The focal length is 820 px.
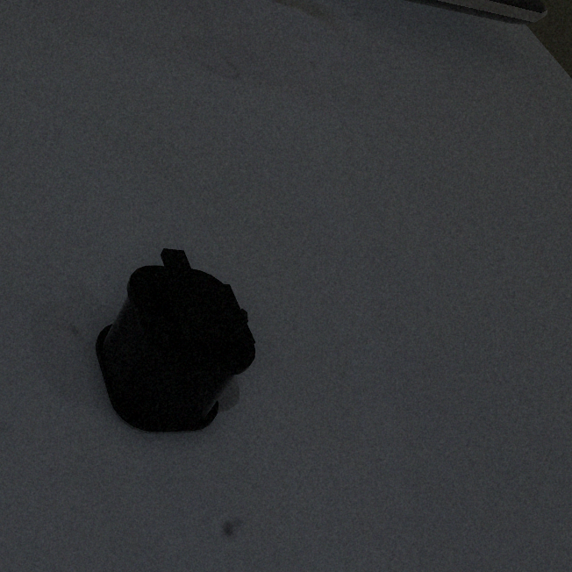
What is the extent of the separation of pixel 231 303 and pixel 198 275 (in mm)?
11

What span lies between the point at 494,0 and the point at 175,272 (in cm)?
34.2

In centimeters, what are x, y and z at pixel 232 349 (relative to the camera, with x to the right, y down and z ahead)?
(-1.1, 1.3, 16.2)

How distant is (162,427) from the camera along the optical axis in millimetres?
165

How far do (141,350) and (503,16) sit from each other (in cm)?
37.9

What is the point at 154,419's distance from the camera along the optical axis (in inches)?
6.45

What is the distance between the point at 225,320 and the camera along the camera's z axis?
0.16m

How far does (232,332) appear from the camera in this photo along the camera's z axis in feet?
0.53

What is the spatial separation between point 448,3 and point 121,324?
33.3cm

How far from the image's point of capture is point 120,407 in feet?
0.54

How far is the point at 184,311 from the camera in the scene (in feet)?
0.52

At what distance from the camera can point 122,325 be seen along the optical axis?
0.536ft

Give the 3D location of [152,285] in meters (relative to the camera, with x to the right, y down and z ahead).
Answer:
(-0.027, 0.000, 0.165)

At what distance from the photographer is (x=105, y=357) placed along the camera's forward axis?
169 mm

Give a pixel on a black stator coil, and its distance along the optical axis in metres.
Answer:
(195, 339), 0.155 metres
